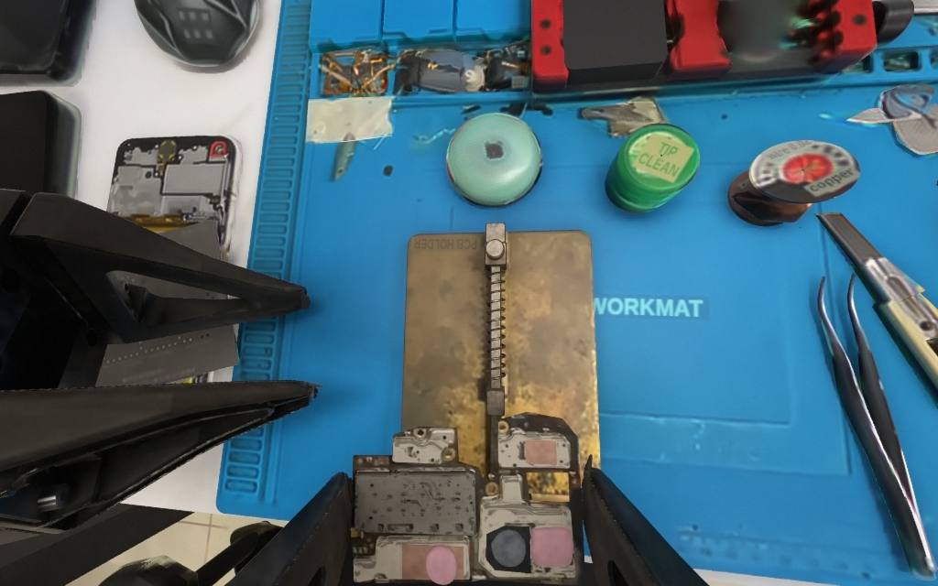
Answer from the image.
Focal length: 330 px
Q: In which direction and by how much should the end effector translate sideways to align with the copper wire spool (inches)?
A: 5.0 to the right
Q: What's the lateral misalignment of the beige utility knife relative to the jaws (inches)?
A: 6.7 to the right
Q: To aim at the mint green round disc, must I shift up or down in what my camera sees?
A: up
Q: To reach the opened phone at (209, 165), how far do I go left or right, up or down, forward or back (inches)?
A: 5.6 to the left, 3.1 up, 4.9 forward
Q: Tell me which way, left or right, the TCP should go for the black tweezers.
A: right
